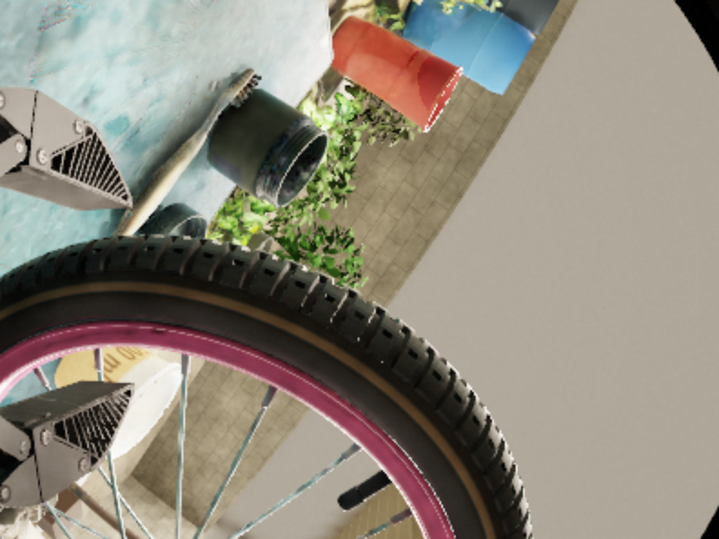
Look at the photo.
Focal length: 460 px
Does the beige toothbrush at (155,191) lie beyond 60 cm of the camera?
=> No
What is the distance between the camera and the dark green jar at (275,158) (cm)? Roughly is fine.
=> The camera is 36 cm from the dark green jar at (275,158).
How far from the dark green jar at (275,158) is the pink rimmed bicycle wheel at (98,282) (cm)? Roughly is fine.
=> That's roughly 21 cm.
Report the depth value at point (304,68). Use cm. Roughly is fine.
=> Roughly 45 cm from the viewpoint.
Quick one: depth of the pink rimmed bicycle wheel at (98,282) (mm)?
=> Somewhere near 175 mm.
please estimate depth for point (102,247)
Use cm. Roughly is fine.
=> Point (102,247) sits about 18 cm away.
